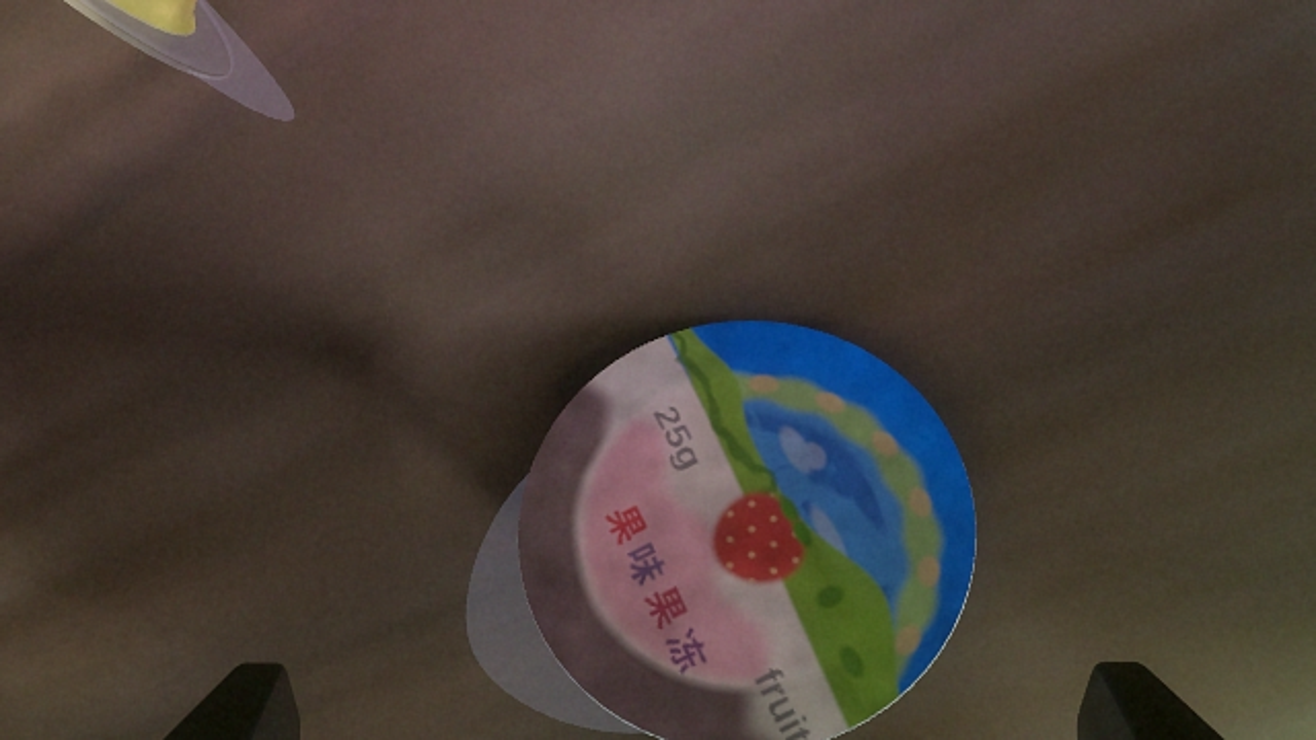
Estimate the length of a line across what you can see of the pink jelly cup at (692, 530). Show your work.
Physical size ≈ 5.3 cm
Edge pixels: (489, 530), (976, 530)
Apparent size = 976 − 489 = 487 px
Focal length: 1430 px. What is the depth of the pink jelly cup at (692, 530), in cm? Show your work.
Distance = focal length × physical size / apparent size = 1430 × 5.3 / 487 = 15.6 cm
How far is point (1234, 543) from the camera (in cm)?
18.4
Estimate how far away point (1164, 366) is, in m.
0.166
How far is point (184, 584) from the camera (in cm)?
20.4
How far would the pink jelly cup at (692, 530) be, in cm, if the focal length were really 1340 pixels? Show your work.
Distance = focal length × physical size / apparent size = 1340 × 5.3 / 487 = 14.6 cm
